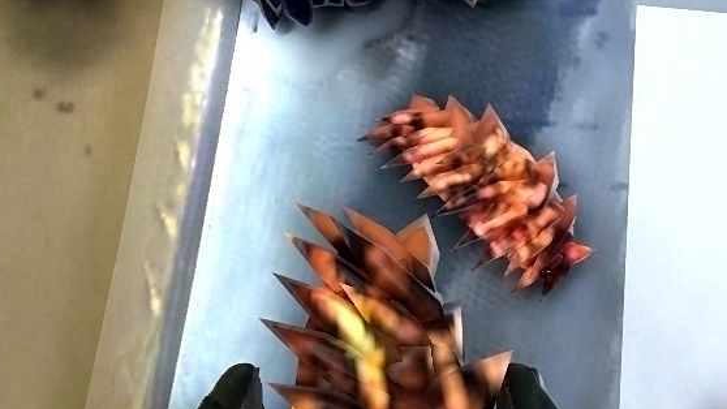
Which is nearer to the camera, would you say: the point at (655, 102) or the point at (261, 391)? point at (261, 391)
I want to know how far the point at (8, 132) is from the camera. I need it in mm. 202
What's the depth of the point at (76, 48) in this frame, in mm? 205
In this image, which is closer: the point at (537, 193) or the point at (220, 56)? point at (537, 193)
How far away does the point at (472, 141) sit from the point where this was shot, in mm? 178
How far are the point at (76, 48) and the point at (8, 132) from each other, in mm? 31
